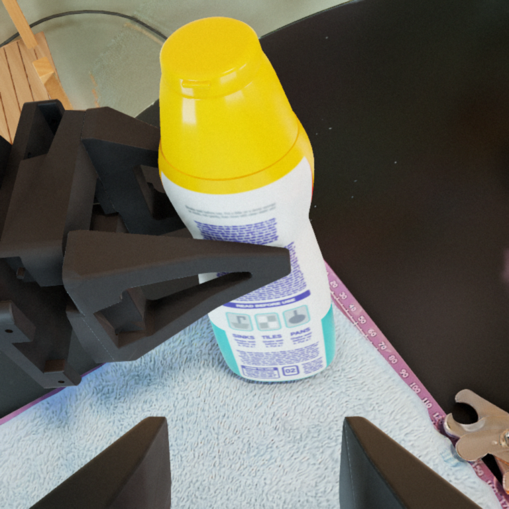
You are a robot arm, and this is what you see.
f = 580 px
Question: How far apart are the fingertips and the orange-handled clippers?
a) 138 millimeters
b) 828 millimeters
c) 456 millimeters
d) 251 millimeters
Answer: d)

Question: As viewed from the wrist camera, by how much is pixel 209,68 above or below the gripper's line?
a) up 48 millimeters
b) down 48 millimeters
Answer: a)

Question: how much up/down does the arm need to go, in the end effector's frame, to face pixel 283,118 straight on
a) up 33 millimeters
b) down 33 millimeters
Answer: a)

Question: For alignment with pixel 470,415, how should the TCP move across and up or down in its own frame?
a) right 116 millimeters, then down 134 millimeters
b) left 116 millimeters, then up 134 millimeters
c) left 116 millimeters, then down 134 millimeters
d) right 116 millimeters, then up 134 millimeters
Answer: a)

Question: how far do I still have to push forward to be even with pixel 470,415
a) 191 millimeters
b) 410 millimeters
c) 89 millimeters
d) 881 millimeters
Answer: a)

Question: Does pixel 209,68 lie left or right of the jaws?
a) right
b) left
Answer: b)

